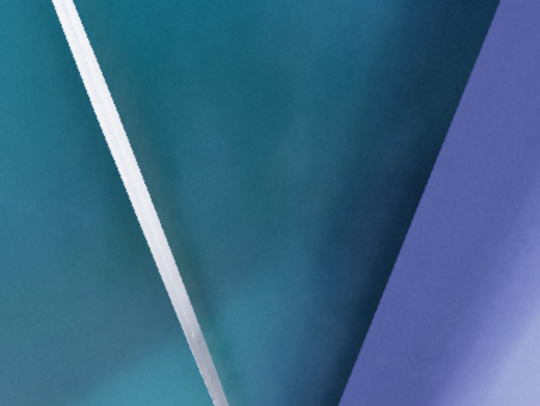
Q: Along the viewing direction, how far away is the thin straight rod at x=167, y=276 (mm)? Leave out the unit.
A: 96
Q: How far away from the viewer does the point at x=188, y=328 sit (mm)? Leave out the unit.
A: 104
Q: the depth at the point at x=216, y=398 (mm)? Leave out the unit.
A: 117
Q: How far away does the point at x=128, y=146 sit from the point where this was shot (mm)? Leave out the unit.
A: 81
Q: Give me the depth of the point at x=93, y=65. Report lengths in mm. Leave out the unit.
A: 73
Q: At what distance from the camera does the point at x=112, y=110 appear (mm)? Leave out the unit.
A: 77
